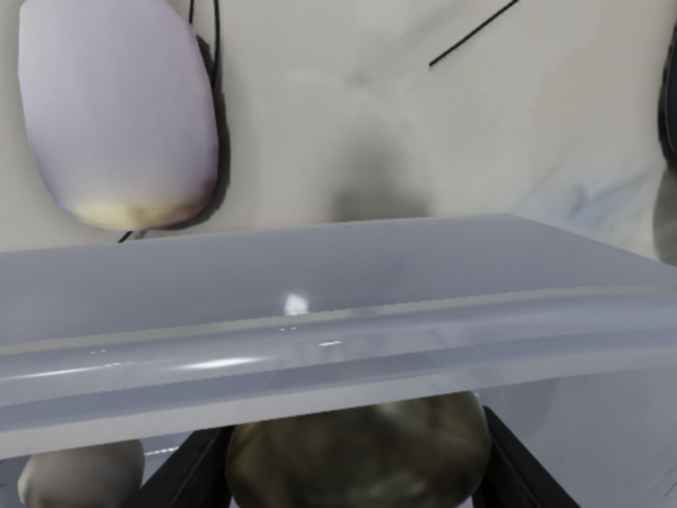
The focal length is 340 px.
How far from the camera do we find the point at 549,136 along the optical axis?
0.12 meters

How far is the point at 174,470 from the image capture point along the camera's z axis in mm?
70

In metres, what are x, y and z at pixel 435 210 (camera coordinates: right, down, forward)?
(0.035, -0.016, 0.122)

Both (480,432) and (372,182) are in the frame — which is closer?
(480,432)

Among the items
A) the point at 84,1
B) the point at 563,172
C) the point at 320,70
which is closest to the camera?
the point at 84,1

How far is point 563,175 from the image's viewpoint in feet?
0.42

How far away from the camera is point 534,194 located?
128mm

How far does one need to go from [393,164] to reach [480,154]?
32mm

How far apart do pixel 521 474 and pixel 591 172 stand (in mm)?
114

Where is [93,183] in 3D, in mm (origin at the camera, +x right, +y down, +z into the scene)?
(-56, -16, 78)

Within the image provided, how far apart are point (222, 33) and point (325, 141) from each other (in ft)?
0.13

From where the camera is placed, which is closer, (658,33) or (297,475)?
(297,475)

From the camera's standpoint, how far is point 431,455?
0.225ft

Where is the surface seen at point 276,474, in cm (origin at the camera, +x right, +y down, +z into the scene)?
(-1.3, 4.6, 7.2)

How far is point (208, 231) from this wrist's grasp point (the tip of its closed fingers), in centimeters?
7.1

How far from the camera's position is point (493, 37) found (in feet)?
0.34

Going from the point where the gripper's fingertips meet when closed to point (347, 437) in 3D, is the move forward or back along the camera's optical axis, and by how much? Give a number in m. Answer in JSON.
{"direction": "back", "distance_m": 0.032}

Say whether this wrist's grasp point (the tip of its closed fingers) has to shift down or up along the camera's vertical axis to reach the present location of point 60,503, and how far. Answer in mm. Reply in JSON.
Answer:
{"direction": "down", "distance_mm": 24}

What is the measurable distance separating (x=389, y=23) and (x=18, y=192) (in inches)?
4.48

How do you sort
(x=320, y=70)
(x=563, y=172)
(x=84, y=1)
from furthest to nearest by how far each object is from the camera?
1. (x=563, y=172)
2. (x=320, y=70)
3. (x=84, y=1)

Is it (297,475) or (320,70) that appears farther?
(320,70)

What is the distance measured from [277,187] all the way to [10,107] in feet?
0.23

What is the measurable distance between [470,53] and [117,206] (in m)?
0.11

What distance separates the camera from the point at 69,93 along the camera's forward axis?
0.07 m

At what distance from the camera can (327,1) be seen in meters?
0.09

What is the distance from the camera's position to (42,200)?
0.313ft

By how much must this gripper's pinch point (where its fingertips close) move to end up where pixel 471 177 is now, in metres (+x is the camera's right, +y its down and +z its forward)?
(0.043, -0.074, 0.023)
